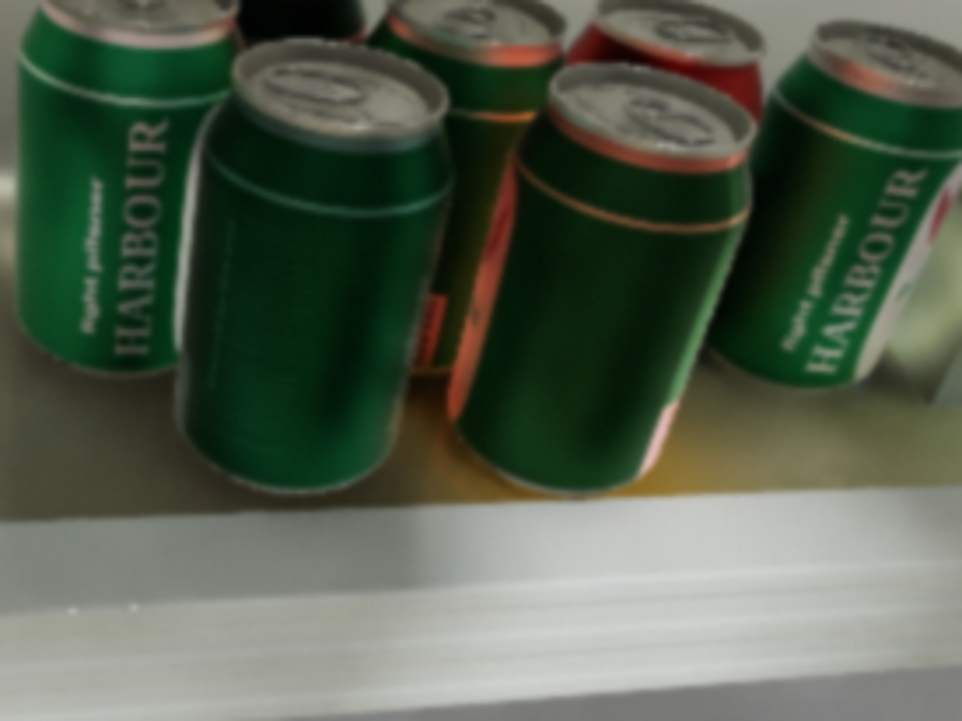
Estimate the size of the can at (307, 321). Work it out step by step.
Physical size ≈ 12.2 cm
Edges: (286, 493), (342, 42)
Size in the image = √((342 − 286)² + (493 − 42)²) = 454 px
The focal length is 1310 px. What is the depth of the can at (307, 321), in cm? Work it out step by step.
Distance = focal length × physical size ÷ size in the image = 1310 × 12.2 ÷ 454 = 35.2 cm
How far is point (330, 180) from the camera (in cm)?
31.0
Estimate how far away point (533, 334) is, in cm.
35.6
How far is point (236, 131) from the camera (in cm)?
31.9
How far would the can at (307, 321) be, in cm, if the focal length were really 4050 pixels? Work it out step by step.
Distance = focal length × physical size ÷ size in the image = 4050 × 12.2 ÷ 454 = 108.8 cm
